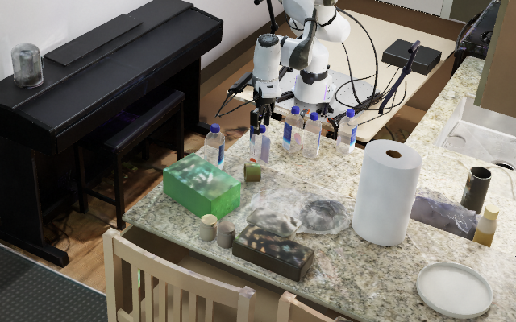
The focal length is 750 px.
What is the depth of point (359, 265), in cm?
216.3
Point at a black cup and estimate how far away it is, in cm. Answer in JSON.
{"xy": [476, 190], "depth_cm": 252.3}
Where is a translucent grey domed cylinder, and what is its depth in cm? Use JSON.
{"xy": [28, 64], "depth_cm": 315.7}
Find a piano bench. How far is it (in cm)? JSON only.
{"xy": [160, 101], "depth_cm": 379.8}
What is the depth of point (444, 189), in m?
2.71
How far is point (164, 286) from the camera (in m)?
2.02
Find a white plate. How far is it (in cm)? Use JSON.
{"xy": [459, 297], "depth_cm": 207.1}
